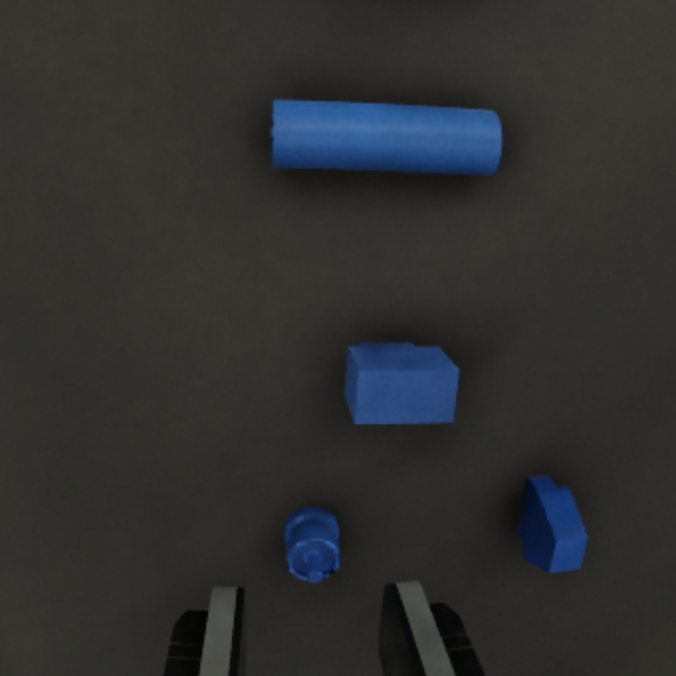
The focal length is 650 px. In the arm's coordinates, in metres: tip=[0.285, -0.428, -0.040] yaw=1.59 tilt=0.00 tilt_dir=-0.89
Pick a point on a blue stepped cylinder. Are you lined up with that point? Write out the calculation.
Blue stepped cylinder: at (320, 544)
Going straight down, the gripper lands at: (310, 575)
Gap right in the picture: about 0.003 m
Gap up in the picture: about 0.004 m
Picture right, in the arm's axes = (cos(yaw), sin(yaw)) = (cos(1.59), sin(1.59)) = (-0.019, 1.000)
Picture up, in the arm's axes = (-sin(yaw), cos(yaw)) = (-1.000, -0.019)
Move = gap right * picture right + gap up * picture up = 0.003 * (-0.019, 1.000) + 0.004 * (-1.000, -0.019) = (-0.004, 0.003) m
Target = tip + move = (0.285, -0.428) + (-0.004, 0.003) = (0.281, -0.425) m
Length of the move = sqrt((-0.004)^2 + 0.003^2) = 0.005 m
Lined up (within 0.02 m)? 0.005 < 0.02, so yes
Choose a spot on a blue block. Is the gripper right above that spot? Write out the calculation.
Blue block: at (387, 377)
Going straight down, the gripper lands at: (310, 575)
Gap right in the picture: about 0.014 m
Gap up in the picture: about 0.053 m
Picture right, in the arm's axes = (cos(yaw), sin(yaw)) = (cos(1.59), sin(1.59)) = (-0.019, 1.000)
Picture up, in the arm's axes = (-sin(yaw), cos(yaw)) = (-1.000, -0.019)
Move = gap right * picture right + gap up * picture up = 0.014 * (-0.019, 1.000) + 0.053 * (-1.000, -0.019) = (-0.053, 0.013) m
Target = tip + move = (0.285, -0.428) + (-0.053, 0.013) = (0.232, -0.415) m
Length of the move = sqrt((-0.053)^2 + 0.013^2) = 0.055 m
Lined up (within 0.02 m)? 0.055 >= 0.02, so no
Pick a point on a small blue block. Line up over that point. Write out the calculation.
Small blue block: at (546, 510)
Going straight down, the gripper lands at: (310, 575)
Gap right in the picture: about 0.059 m
Gap up in the picture: about 0.012 m
Picture right, in the arm's axes = (cos(yaw), sin(yaw)) = (cos(1.59), sin(1.59)) = (-0.019, 1.000)
Picture up, in the arm's axes = (-sin(yaw), cos(yaw)) = (-1.000, -0.019)
Move = gap right * picture right + gap up * picture up = 0.059 * (-0.019, 1.000) + 0.012 * (-1.000, -0.019) = (-0.013, 0.059) m
Target = tip + move = (0.285, -0.428) + (-0.013, 0.059) = (0.272, -0.369) m
Length of the move = sqrt((-0.013)^2 + 0.059^2) = 0.060 m
Lined up to begin with (within 0.02 m)? 0.060 >= 0.02, so no
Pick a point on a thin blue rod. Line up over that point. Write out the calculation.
Thin blue rod: at (425, 143)
Going straight down, the gripper lands at: (310, 575)
Gap right in the picture: about 0.023 m
Gap up in the picture: about 0.099 m
Picture right, in the arm's axes = (cos(yaw), sin(yaw)) = (cos(1.59), sin(1.59)) = (-0.019, 1.000)
Picture up, in the arm's axes = (-sin(yaw), cos(yaw)) = (-1.000, -0.019)
Move = gap right * picture right + gap up * picture up = 0.023 * (-0.019, 1.000) + 0.099 * (-1.000, -0.019) = (-0.099, 0.021) m
Target = tip + move = (0.285, -0.428) + (-0.099, 0.021) = (0.186, -0.407) m
Length of the move = sqrt((-0.099)^2 + 0.021^2) = 0.101 m
Lined up to begin with (within 0.02 m)? 0.101 >= 0.02, so no
